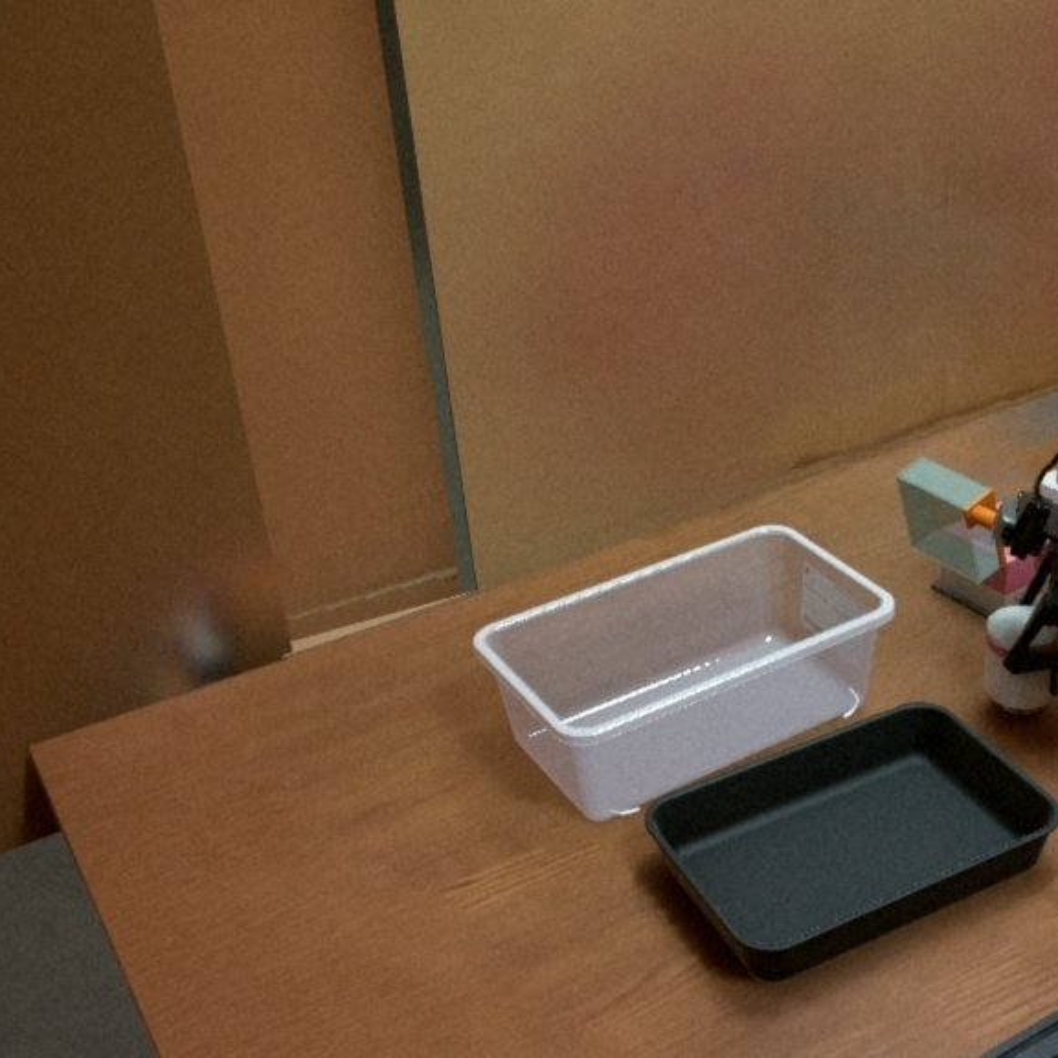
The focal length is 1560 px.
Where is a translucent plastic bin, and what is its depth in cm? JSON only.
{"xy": [755, 619], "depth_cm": 141.6}
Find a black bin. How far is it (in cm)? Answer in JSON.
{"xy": [774, 893], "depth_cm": 113.1}
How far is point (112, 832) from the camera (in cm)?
122.4
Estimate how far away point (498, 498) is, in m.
1.496
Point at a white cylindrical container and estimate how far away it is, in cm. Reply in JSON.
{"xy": [1012, 693], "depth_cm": 127.8}
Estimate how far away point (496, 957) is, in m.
1.091
